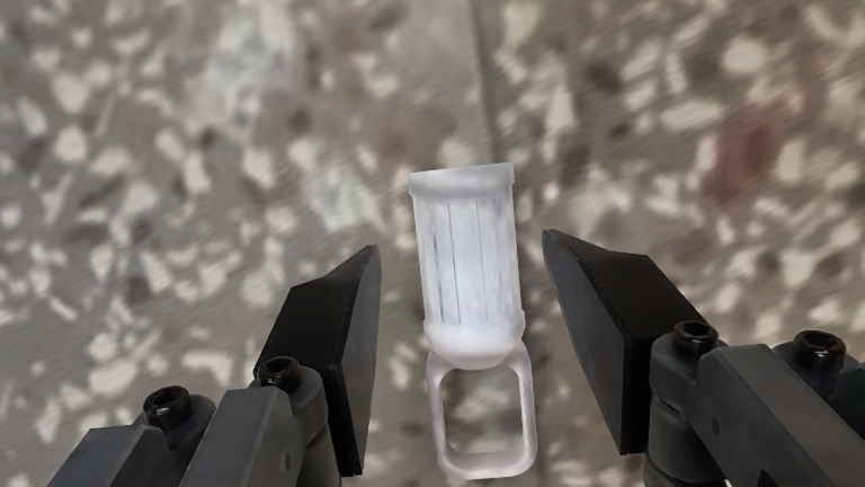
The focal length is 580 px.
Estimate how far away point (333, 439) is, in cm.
8.5
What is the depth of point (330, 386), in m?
0.08
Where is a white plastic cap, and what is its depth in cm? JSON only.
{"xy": [464, 286], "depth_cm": 14.1}
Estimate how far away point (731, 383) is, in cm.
5.8
